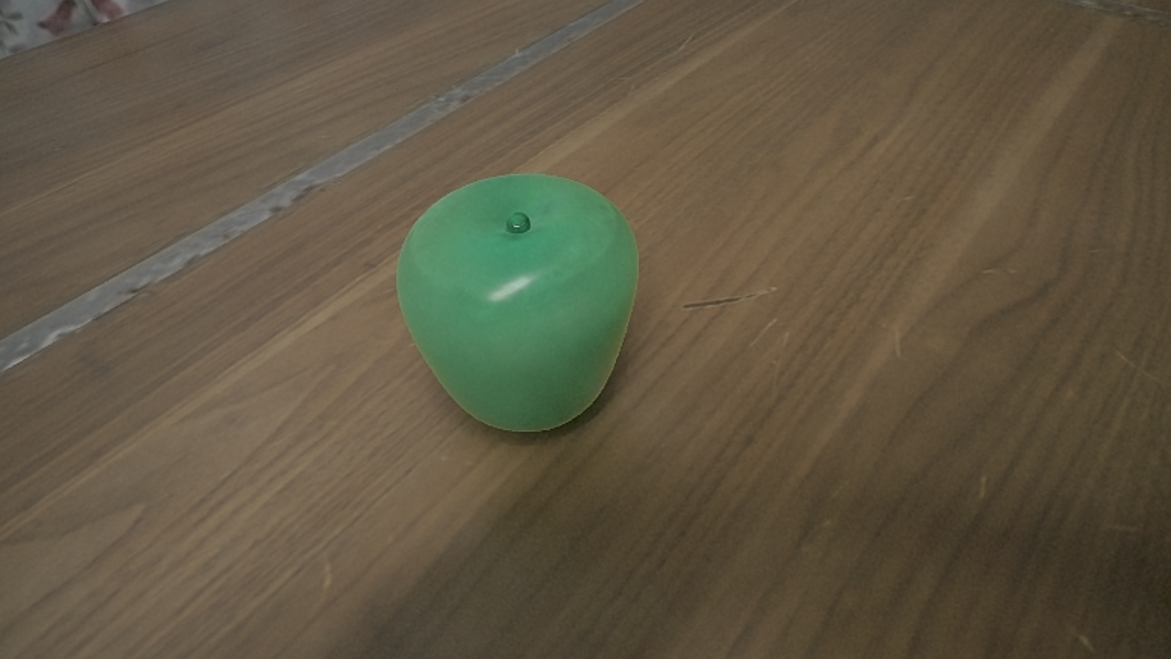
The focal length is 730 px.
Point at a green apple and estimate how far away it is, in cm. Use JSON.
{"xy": [543, 328], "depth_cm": 18.5}
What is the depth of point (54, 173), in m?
0.35
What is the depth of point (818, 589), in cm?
19.7
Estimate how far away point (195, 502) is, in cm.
22.1
